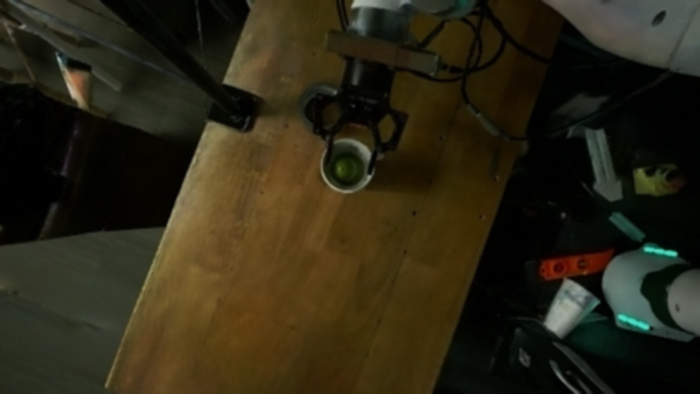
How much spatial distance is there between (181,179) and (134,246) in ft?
1.121

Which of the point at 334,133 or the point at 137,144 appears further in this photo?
the point at 137,144

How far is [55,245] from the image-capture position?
156.9 centimetres

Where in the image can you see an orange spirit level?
(573,264)

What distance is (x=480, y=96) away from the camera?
0.743 meters

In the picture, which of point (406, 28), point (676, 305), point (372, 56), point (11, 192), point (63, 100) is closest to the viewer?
point (372, 56)

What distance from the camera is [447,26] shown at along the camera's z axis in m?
0.748

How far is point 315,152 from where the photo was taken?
0.736 meters

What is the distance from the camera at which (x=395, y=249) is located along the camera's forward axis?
730 mm

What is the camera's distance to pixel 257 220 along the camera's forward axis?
2.394 feet

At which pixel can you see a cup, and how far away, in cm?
[569, 304], 75.0 cm

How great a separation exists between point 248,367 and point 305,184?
1.217 ft

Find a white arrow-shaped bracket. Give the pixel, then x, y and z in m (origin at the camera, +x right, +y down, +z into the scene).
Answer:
[594, 144], at (0.546, -0.118, 0.833)

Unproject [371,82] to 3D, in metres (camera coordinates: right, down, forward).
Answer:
(0.029, -0.158, 0.514)

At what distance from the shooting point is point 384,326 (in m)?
0.724

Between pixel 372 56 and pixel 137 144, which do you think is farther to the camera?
pixel 137 144

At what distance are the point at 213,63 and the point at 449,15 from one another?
1379mm

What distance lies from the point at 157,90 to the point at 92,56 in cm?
32.0

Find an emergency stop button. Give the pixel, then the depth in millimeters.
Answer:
[673, 175], 746 millimeters

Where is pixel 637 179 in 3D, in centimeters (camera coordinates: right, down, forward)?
(63.4, -3.8, 82.0)

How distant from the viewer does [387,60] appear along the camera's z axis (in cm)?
45.1
